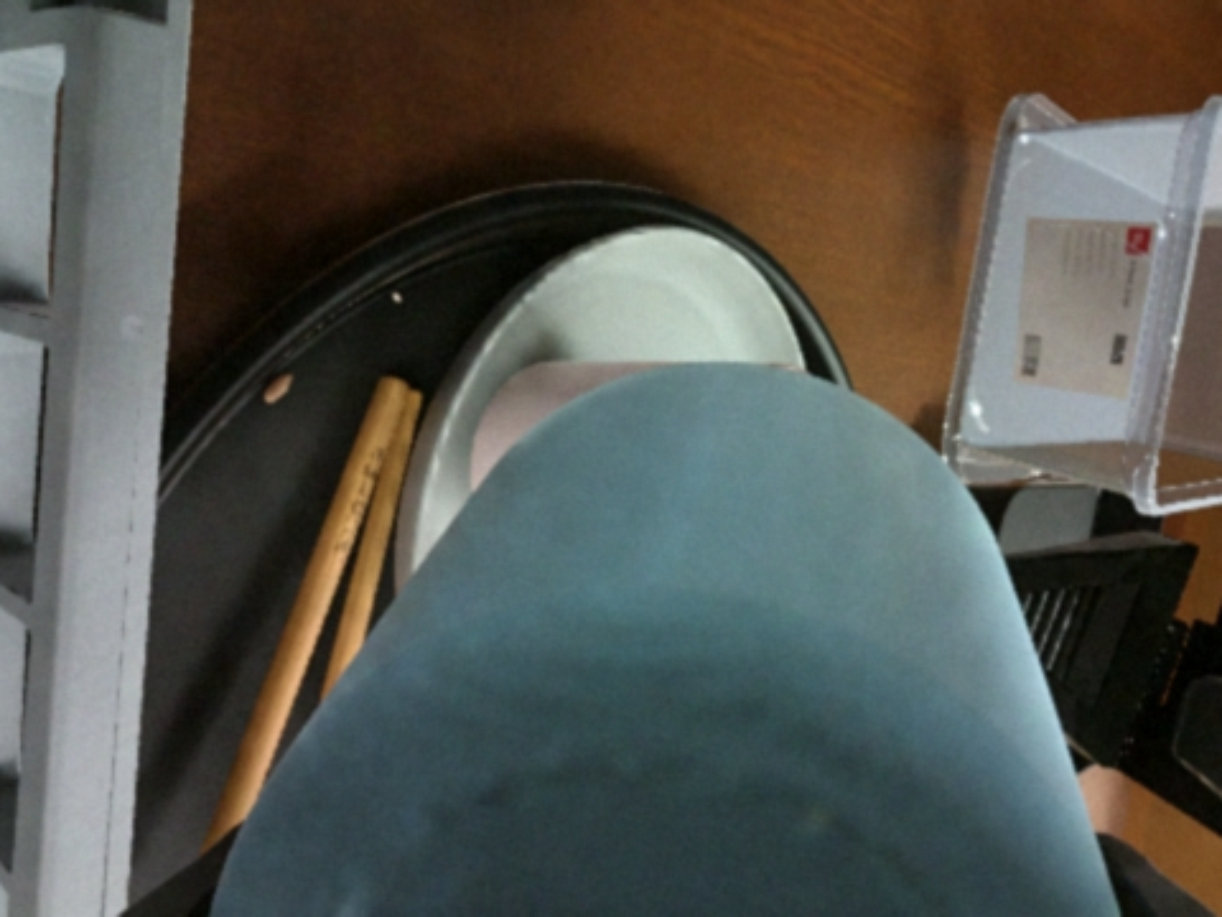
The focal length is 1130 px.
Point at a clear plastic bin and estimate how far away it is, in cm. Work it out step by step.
Pixel: (1146, 278)
Edges: (1121, 493), (1192, 112)
Span in the image = √((1192 - 1121)² + (493 - 112)²) = 388 px
Physical span ≈ 16.7 cm
Distance from the camera = focal length × physical span / span in the image = 1130 × 16.7 / 388 = 48.6 cm
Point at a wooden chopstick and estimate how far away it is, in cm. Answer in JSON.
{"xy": [266, 729], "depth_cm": 27.0}
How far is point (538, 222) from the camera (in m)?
0.309
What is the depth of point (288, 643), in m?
0.275
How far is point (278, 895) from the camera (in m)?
0.064
